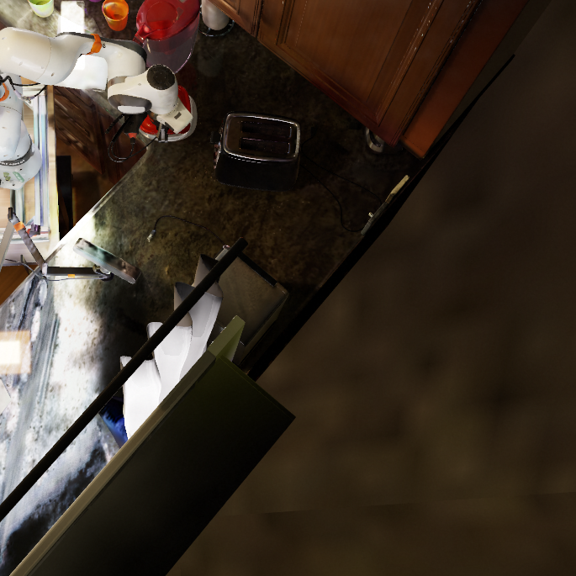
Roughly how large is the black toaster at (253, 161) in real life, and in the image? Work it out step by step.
Actual span ≈ 23.4 cm
Edges: (251, 189), (259, 112)
Apparent span = √((259 - 251)² + (189 - 112)²) = 77 px
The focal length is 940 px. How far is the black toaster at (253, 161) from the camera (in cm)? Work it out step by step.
Distance from the camera = focal length · actual span / apparent span = 940 · 23.4 / 77 = 285.7 cm
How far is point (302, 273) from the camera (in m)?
2.742
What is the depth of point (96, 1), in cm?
290.9
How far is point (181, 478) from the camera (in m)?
1.391
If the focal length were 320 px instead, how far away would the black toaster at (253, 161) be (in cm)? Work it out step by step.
Distance from the camera = focal length · actual span / apparent span = 320 · 23.4 / 77 = 97.2 cm
